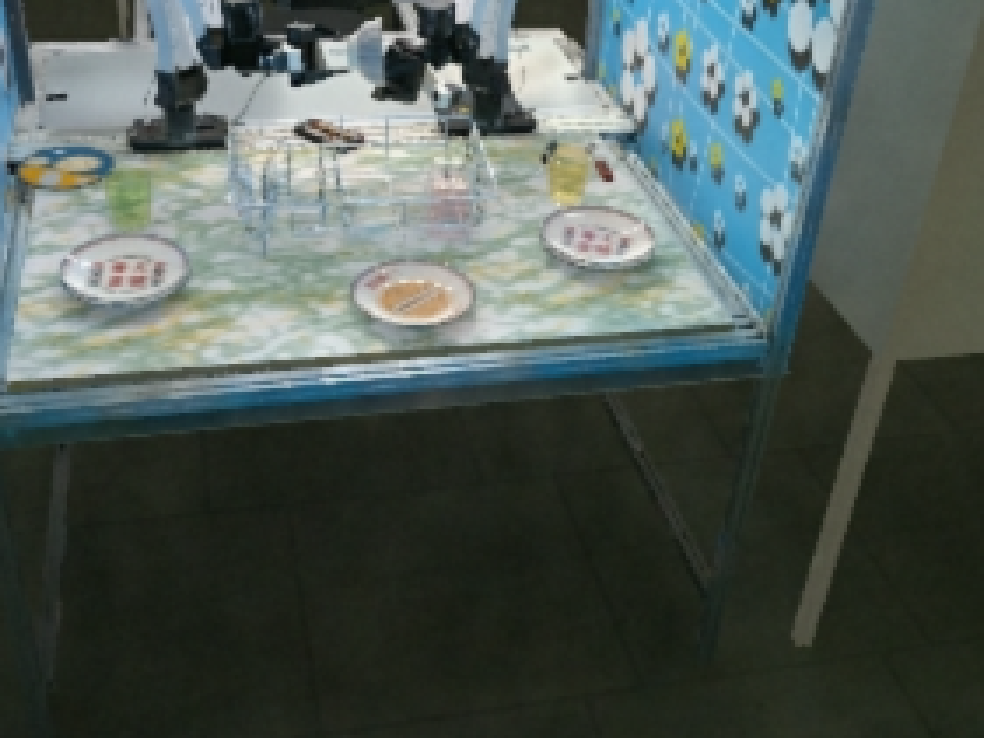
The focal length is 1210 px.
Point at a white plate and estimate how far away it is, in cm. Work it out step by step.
Pixel: (425, 285)
Endpoints: (351, 293), (476, 293)
Size in pixels = 476 − 351 = 125 px
Actual size ≈ 19.7 cm
Depth = focal length × actual size / size in pixels = 1210 × 19.7 / 125 = 190.7 cm
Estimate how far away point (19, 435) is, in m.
1.72
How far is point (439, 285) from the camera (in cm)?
195.2
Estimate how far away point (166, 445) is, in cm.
275.8
